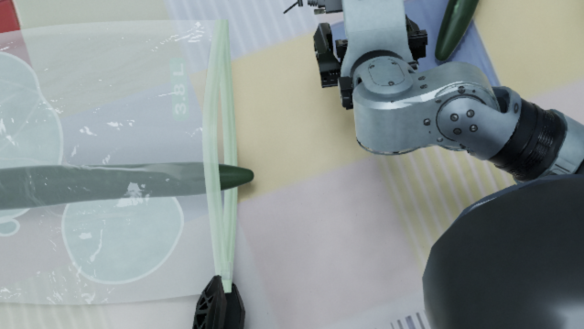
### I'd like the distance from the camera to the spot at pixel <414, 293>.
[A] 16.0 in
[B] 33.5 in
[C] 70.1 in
B

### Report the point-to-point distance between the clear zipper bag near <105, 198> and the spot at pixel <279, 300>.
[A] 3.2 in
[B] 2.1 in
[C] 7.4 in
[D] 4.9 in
C

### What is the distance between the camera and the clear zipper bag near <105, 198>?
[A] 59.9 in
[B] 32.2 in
B

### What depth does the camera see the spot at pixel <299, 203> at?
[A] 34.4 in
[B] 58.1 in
A

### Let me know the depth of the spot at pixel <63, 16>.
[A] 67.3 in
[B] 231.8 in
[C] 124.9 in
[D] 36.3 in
D

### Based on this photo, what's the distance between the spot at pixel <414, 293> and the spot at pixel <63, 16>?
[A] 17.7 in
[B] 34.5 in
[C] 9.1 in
A

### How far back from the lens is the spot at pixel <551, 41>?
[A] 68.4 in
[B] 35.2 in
B

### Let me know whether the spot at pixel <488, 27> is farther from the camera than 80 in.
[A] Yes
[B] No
B

